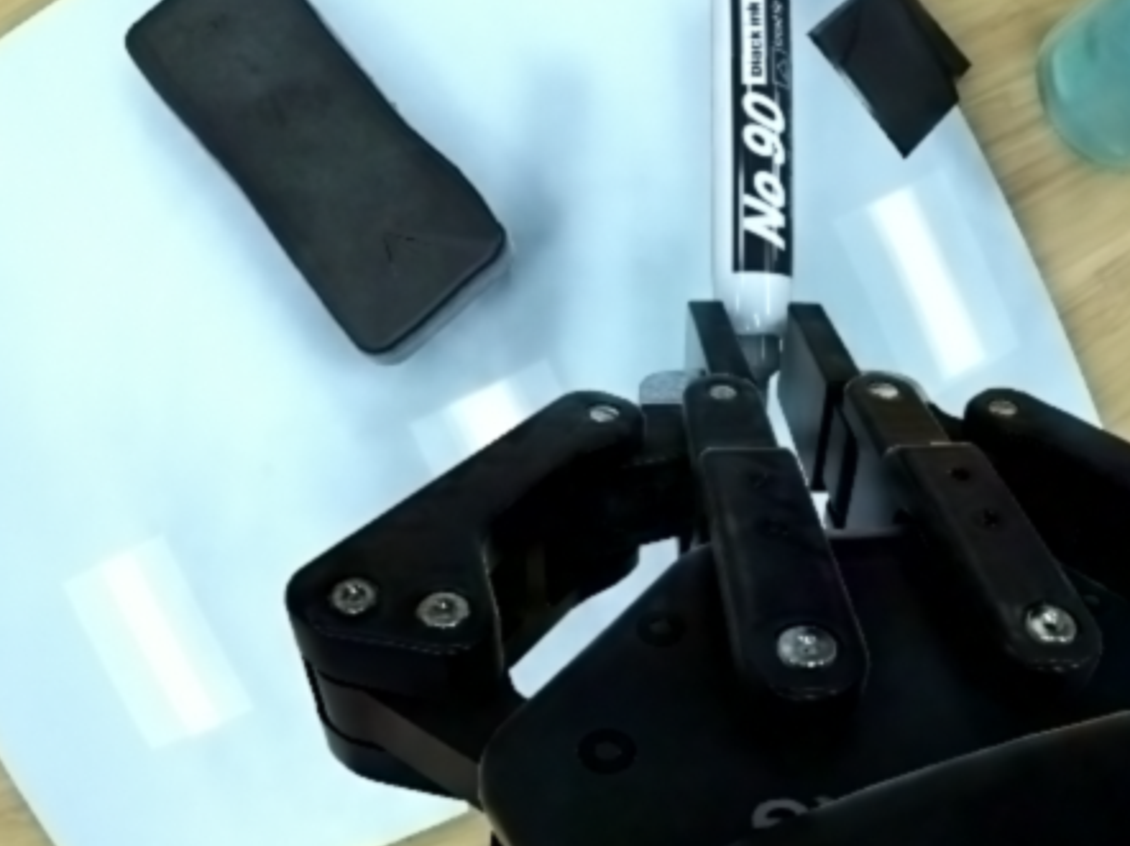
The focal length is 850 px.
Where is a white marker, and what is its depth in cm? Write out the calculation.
Position in the image: (763, 205)
Opposite edges: (713, 232), (792, 230)
Size in the image = sqrt((792 - 713)^2 + (232 - 230)^2) = 79 px
Physical size ≈ 1.6 cm
Distance = focal length * physical size / size in the image = 850 * 1.6 / 79 = 17.2 cm
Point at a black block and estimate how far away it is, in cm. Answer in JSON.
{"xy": [295, 75], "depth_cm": 20.9}
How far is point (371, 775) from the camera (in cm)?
8.9
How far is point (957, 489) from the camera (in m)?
0.094
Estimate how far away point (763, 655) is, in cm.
7.1
